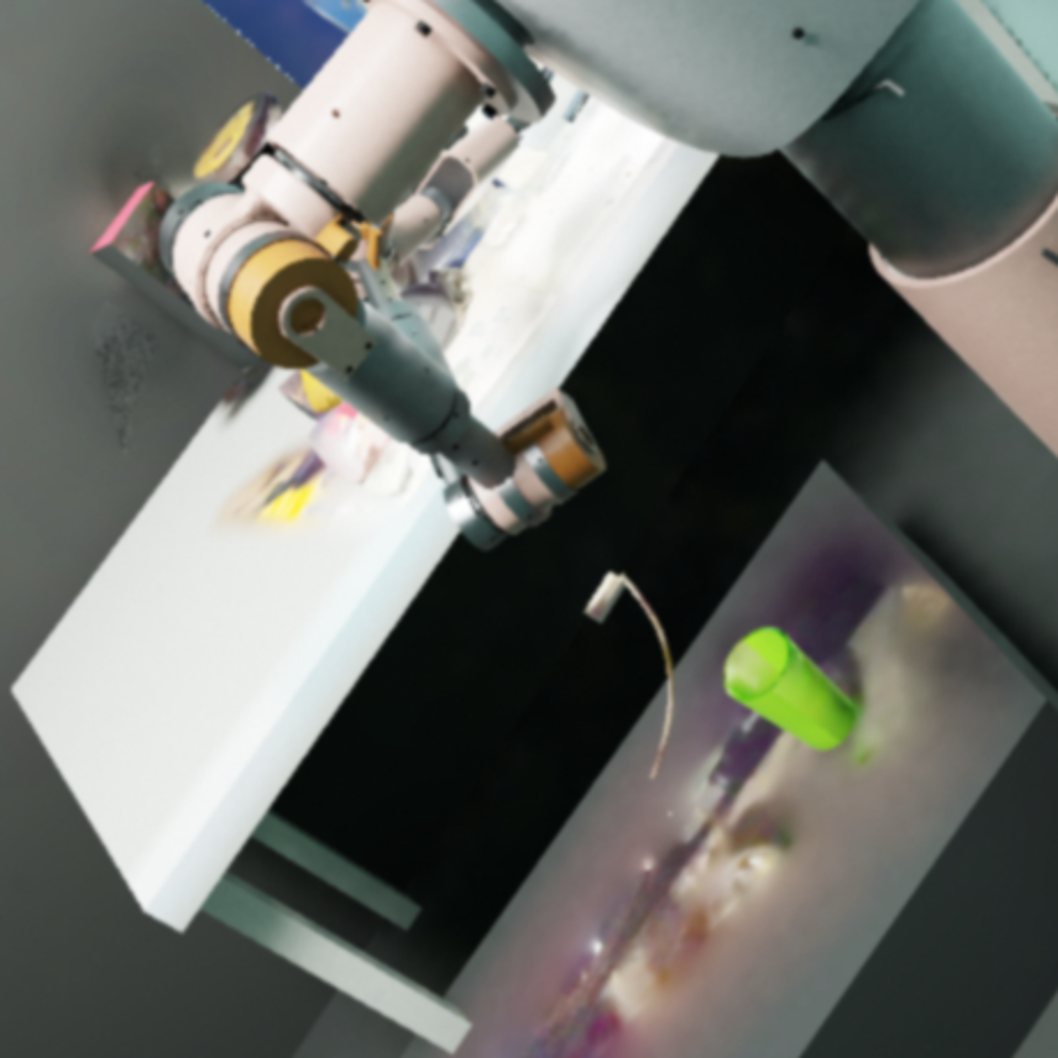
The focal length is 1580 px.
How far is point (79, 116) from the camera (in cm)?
214.7
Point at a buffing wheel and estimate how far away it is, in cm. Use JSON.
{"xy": [229, 144], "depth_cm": 188.7}
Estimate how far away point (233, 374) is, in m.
2.29
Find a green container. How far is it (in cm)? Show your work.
Location: (812, 720)
Edge pixels: (737, 644), (837, 744)
Span in the image = √((837 − 737)² + (744 − 644)²) = 141 px
True span ≈ 14.8 cm
Depth = focal length × true span ÷ span in the image = 1580 × 14.8 ÷ 141 = 165.8 cm
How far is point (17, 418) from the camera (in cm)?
216.4
